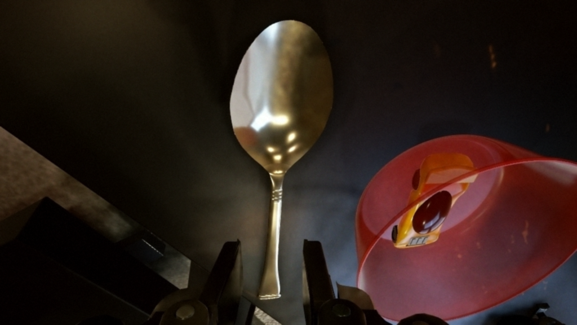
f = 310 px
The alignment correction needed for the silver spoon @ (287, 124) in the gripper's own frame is 0.006m right and 0.052m up.
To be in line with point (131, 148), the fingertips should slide 0.068m left.
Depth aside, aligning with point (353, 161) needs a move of 0.042m right and 0.029m up.
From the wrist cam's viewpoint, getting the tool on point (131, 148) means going up.
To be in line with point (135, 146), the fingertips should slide 0.066m left.
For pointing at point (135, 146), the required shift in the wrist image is up.
